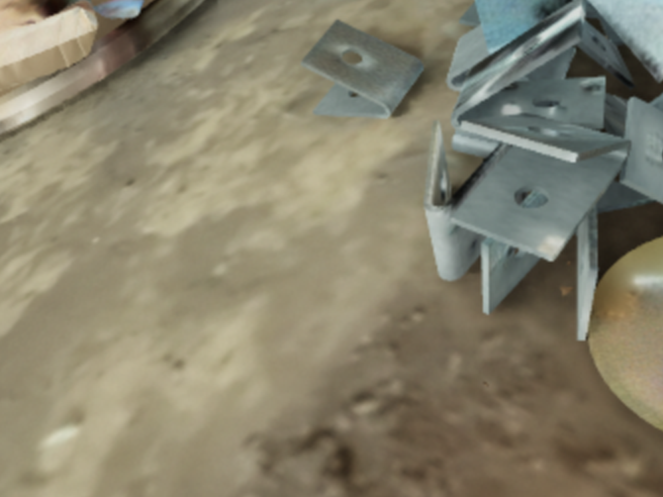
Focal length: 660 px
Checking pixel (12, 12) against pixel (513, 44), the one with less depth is pixel (513, 44).
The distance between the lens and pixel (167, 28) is 43 cm.
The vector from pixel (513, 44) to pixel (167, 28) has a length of 29 cm.
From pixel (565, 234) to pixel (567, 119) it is 4 cm.
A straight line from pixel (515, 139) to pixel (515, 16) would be 9 cm long.
